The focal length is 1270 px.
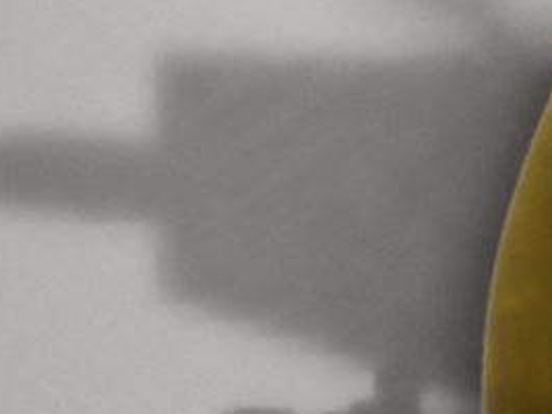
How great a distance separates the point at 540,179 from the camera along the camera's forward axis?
7.50 inches

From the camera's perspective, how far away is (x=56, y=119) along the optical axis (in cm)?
22.3

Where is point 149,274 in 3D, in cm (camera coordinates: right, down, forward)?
(-2.2, 1.2, 22.8)

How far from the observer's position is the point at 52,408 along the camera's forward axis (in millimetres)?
234

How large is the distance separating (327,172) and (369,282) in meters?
0.02

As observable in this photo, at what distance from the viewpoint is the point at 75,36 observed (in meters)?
0.22

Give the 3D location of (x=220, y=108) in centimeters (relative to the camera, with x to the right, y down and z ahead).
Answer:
(-0.9, -1.7, 22.0)

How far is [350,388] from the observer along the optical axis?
0.23 metres

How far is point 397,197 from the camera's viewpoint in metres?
0.22

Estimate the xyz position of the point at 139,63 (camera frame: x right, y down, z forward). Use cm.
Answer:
(-2.3, -2.5, 22.0)

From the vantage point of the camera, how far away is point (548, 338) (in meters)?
0.19

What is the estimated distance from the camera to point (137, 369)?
23.1 centimetres

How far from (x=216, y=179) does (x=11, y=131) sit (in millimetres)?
36

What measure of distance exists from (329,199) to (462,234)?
0.02m

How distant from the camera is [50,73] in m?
0.22
